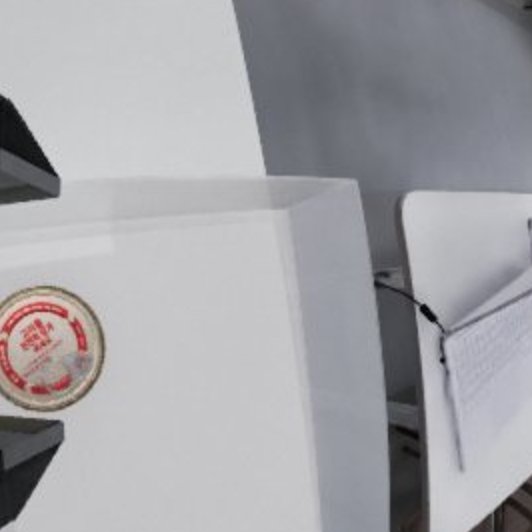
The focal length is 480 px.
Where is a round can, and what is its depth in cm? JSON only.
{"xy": [19, 341], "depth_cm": 26.4}
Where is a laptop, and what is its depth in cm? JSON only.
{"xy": [483, 381], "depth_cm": 71.0}
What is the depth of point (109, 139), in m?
0.326
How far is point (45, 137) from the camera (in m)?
0.303
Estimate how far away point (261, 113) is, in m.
1.341
